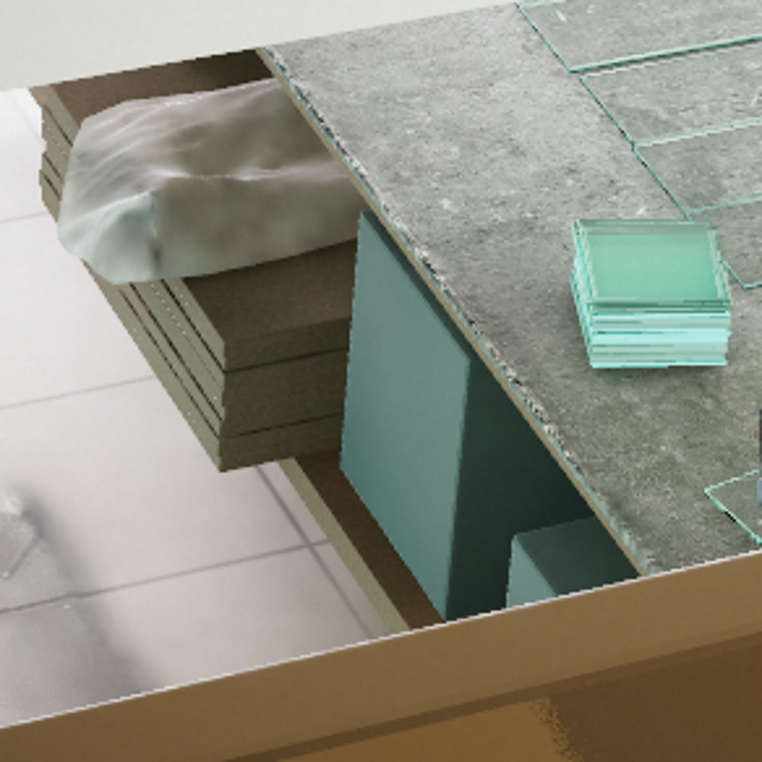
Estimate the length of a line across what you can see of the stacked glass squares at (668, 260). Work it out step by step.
True size ≈ 10.0 cm
Opposite edges: (584, 260), (719, 260)
Size in the image = 719 - 584 = 135 px
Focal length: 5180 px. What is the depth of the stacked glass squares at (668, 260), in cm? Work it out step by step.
Depth = focal length * true size / size in the image = 5180 * 10.0 / 135 = 383.7 cm
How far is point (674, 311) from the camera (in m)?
3.770
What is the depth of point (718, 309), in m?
3.777
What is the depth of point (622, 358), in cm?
379.1
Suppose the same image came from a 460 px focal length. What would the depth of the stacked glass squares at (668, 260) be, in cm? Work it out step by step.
Depth = focal length * true size / size in the image = 460 * 10.0 / 135 = 34.1 cm
